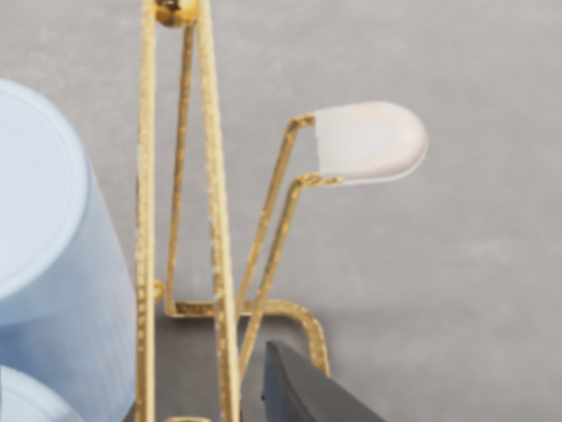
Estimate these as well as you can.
Question: How far off is the gold wire cup rack at <380, 132> from whoever took this picture, in millimetres? Reply in plain English.
Answer: Estimated at 187 millimeters.

Question: What distance is point <403, 256> from the camera at, in millimetres? Reply in plain English.
Answer: I'd say 347 millimeters.

Question: How far back from point <132, 397> is point <223, 100> along the optical axis, in millimetres? Reply in plain English.
Answer: 134 millimeters behind.

Question: Relative to point <264, 219>, how far back does point <309, 229> sit, in millimetres? Reply in plain English.
Answer: It's 121 millimeters deeper.

Question: Estimate how far from the lens point <211, 208> is. Report lengths in millimetres. Reply in plain English.
Answer: Approximately 131 millimeters.

Question: How far does point <401, 219> lie from the point of view of this shot, in millimetres? Reply in plain English.
Answer: Maybe 359 millimeters.

Question: What is the true 3D distance from point <264, 219> to the gold wire cup rack at <380, 132>, in millimetres? Reply in plain English.
Answer: Straight line: 53 millimeters.

Question: Could you tell me how far apart point <309, 229> and point <211, 208> really are, in millimetres? Reply in plain English.
Answer: It comes to 220 millimeters.

